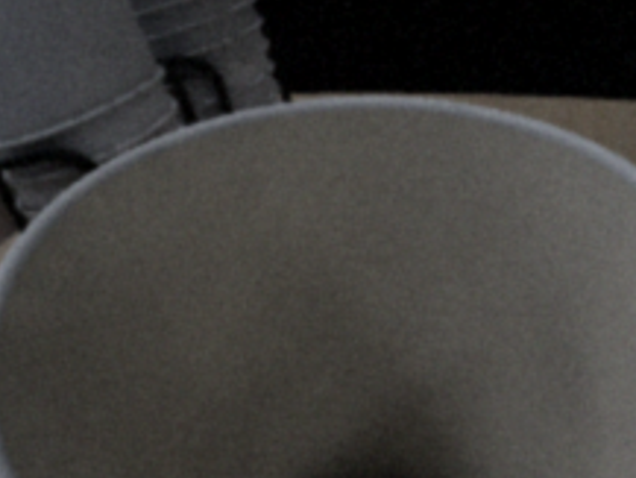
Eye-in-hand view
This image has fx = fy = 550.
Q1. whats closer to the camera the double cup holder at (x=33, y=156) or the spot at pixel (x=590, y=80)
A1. the double cup holder at (x=33, y=156)

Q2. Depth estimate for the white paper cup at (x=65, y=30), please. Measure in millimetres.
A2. 183 mm

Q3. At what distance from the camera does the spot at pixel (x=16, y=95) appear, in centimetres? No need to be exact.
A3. 19 cm

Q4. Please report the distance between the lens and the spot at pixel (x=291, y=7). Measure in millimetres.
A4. 1761 mm

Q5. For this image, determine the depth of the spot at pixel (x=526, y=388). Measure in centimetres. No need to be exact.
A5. 10 cm

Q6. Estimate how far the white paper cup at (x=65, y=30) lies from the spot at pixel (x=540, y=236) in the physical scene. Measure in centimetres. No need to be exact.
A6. 18 cm

